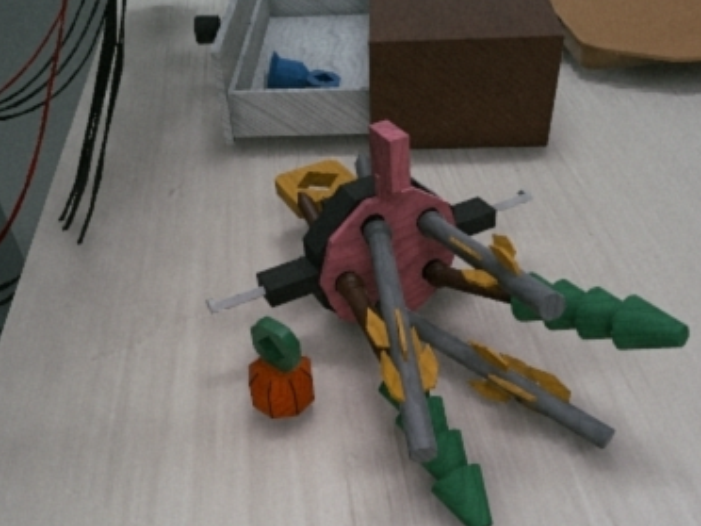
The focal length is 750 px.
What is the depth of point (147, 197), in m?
0.51
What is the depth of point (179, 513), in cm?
32.7
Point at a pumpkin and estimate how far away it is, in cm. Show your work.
Position in the image: (277, 393)
Edges: (248, 367), (310, 367)
Size in pixels = 310 - 248 = 62 px
Actual size ~ 3.0 cm
Depth = focal length * actual size / size in pixels = 750 * 3.0 / 62 = 36.3 cm
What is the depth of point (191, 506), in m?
0.33
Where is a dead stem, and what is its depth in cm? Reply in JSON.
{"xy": [404, 347], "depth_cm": 29.5}
